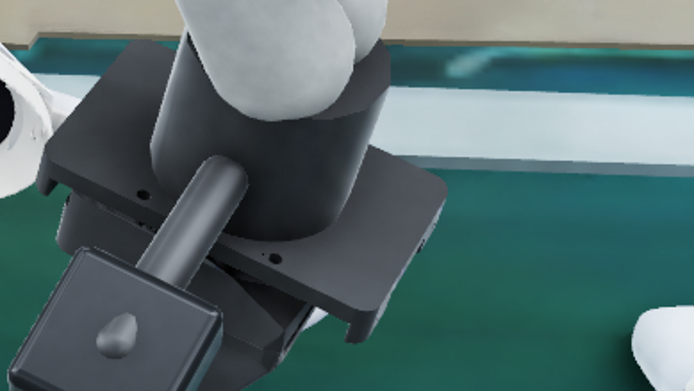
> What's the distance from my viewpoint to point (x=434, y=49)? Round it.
98 cm
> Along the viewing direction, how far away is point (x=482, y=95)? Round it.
96 cm
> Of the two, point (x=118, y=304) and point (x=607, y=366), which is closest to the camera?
point (x=118, y=304)
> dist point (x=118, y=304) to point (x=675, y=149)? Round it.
34 cm
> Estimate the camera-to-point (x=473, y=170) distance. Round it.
94 cm
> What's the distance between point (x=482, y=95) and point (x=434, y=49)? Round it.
3 cm
